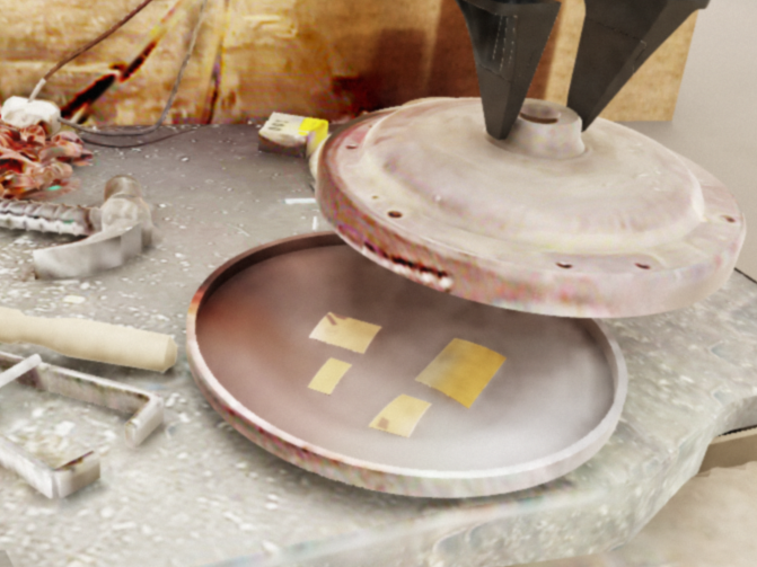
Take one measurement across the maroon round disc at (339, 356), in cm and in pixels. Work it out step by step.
Real size: about 19.6 cm
Opposite edges: (189, 307), (604, 444)
Size in the image = sqrt((604 - 189)^2 + (444 - 307)^2) = 437 px
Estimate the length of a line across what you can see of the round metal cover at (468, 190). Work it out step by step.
Real size: about 19.0 cm
Opposite edges: (319, 153), (737, 257)
Size in the image = sqrt((737 - 319)^2 + (257 - 153)^2) = 431 px
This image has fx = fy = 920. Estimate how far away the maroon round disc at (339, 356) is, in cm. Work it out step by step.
Depth = focal length * real size / size in the image = 920 * 19.6 / 437 = 41.3 cm
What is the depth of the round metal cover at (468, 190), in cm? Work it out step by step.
Depth = focal length * real size / size in the image = 920 * 19.0 / 431 = 40.6 cm
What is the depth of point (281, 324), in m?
0.451
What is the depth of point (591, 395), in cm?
40.6
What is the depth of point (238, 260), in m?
0.470
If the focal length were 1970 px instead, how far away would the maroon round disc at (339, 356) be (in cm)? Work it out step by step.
Depth = focal length * real size / size in the image = 1970 * 19.6 / 437 = 88.4 cm
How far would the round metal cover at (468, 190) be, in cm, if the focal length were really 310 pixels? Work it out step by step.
Depth = focal length * real size / size in the image = 310 * 19.0 / 431 = 13.7 cm
